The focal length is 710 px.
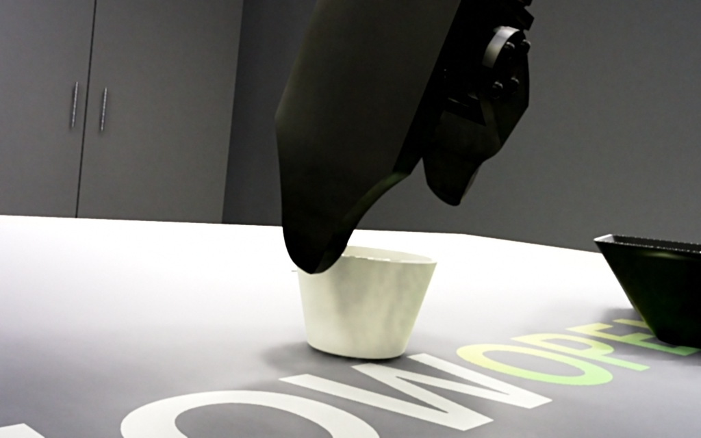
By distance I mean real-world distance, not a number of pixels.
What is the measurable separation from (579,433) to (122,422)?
0.263 feet

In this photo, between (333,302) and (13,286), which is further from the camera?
(13,286)

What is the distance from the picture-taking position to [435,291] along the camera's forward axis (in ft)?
1.004

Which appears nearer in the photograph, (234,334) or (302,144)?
(302,144)

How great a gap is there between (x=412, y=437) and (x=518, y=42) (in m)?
0.083

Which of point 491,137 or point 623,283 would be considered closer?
point 491,137

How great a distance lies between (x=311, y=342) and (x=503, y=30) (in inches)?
3.32

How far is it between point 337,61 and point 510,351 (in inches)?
3.97

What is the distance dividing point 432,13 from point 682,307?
15.1cm

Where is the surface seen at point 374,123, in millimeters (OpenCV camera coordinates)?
(5, -18, 134)

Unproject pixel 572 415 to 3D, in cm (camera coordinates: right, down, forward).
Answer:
(4.4, 3.9, 14.0)

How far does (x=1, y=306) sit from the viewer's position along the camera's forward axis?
0.608 feet

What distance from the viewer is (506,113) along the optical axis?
16.0 cm

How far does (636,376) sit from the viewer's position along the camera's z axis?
181mm

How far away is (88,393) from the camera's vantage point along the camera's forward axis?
0.123m

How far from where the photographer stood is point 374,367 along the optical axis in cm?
16.2

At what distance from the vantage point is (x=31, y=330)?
6.42 inches

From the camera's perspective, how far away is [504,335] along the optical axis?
22.0 cm

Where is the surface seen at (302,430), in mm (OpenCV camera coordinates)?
(-8, 35, 115)

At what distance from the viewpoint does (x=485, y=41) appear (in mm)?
144

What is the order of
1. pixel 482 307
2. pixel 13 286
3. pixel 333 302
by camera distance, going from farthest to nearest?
pixel 482 307 > pixel 13 286 > pixel 333 302

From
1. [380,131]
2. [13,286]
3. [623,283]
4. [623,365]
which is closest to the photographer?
[380,131]

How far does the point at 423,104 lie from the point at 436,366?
2.71 inches
